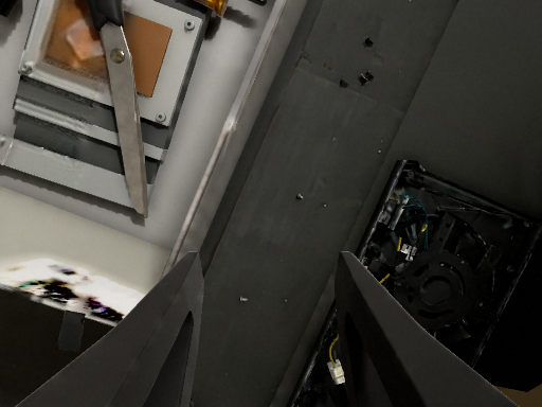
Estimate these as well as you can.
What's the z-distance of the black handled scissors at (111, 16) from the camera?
18.2 cm
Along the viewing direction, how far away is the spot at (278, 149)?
22.4 cm
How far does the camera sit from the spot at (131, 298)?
15.1 cm
